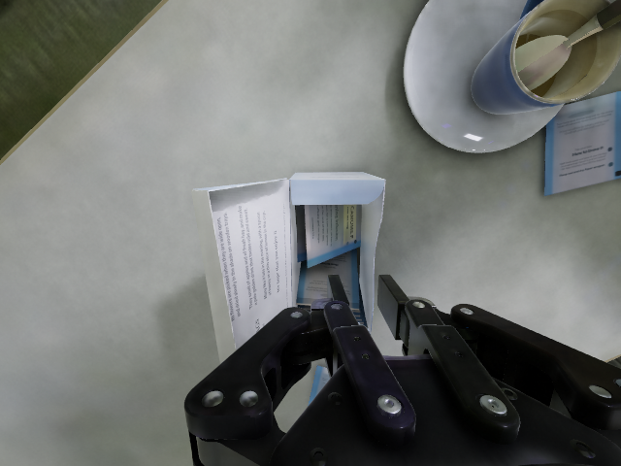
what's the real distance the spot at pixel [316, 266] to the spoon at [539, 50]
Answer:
231 millimetres.
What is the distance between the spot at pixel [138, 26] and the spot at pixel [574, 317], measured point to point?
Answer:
523 millimetres.
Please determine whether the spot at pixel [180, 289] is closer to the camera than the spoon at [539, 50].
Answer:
No.
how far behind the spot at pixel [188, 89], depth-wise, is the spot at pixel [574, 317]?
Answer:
41 millimetres.
